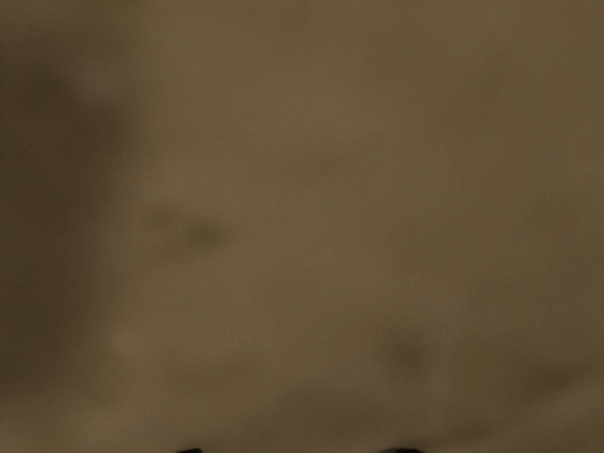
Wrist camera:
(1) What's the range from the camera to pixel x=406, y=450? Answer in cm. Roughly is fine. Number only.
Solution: 9
